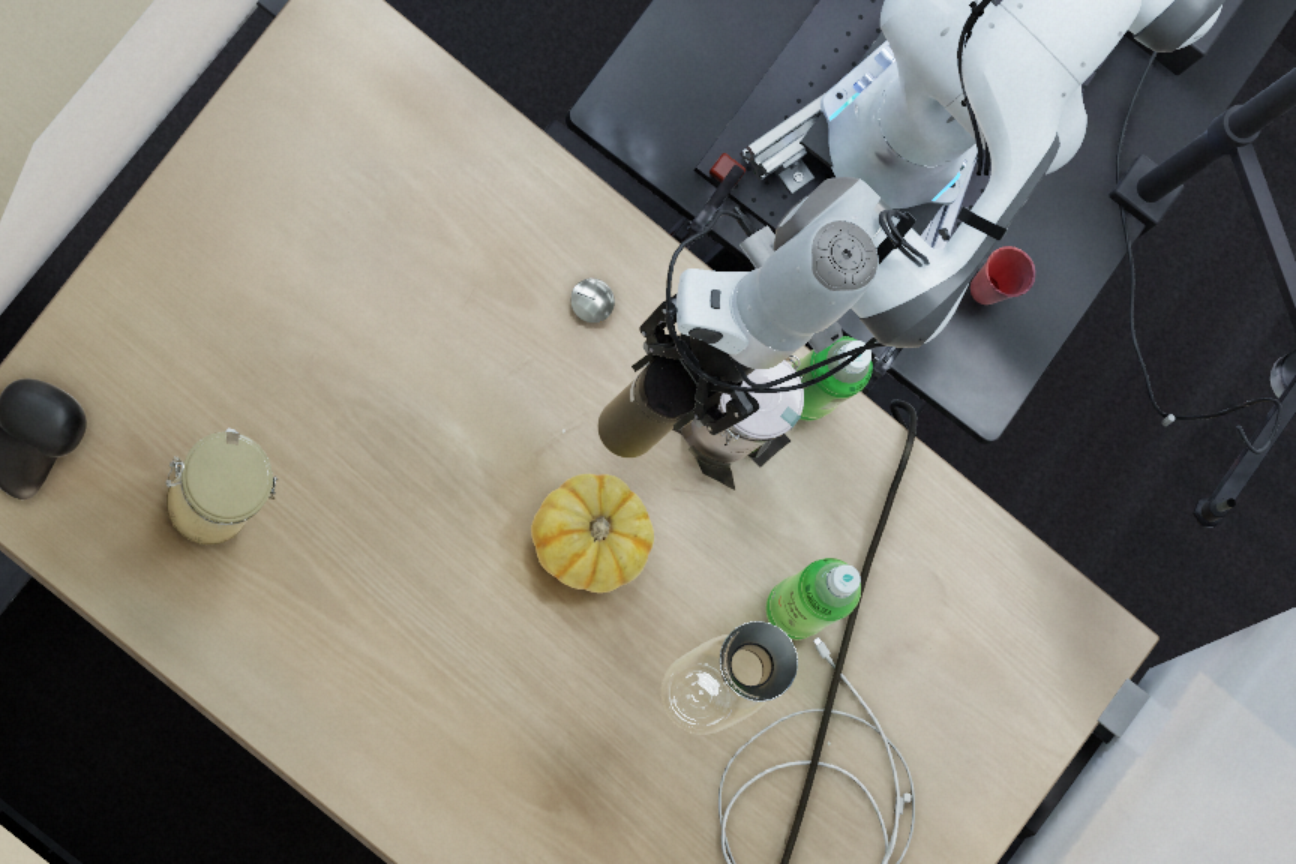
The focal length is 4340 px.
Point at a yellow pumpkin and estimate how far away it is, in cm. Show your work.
Position in the image: (596, 545)
Edges: (550, 492), (635, 577)
Size in pixels = sqrt((635 - 550)^2 + (577 - 492)^2) = 120 px
True size ≈ 12.7 cm
Distance = focal length * true size / size in pixels = 4340 * 12.7 / 120 = 459.3 cm
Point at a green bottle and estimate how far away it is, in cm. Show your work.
Position in the image: (806, 602)
Edges: (797, 573), (828, 625)
Size in pixels = sqrt((828 - 797)^2 + (625 - 573)^2) = 61 px
True size ≈ 6.3 cm
Distance = focal length * true size / size in pixels = 4340 * 6.3 / 61 = 448.2 cm
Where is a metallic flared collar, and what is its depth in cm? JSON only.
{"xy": [774, 641], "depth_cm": 441.0}
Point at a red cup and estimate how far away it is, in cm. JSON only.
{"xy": [1005, 284], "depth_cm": 488.1}
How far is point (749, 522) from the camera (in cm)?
468.3
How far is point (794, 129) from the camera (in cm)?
484.0
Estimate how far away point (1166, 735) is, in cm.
453.5
